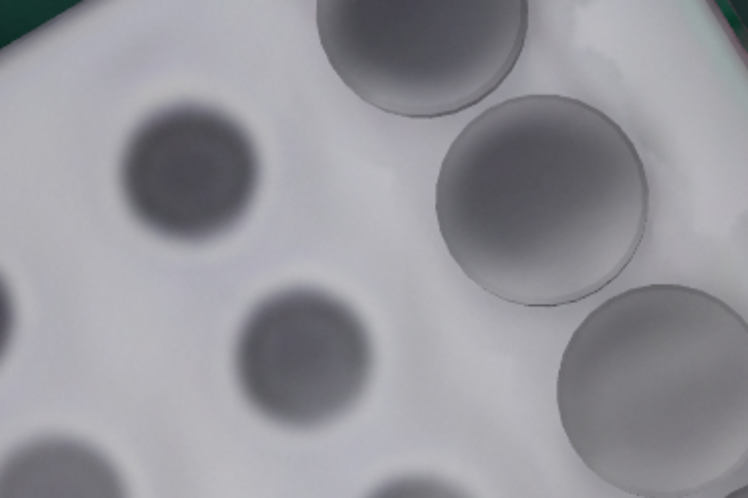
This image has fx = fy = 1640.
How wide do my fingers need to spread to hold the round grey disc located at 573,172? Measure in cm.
2.0 centimeters
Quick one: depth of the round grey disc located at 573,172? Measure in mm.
152 millimeters
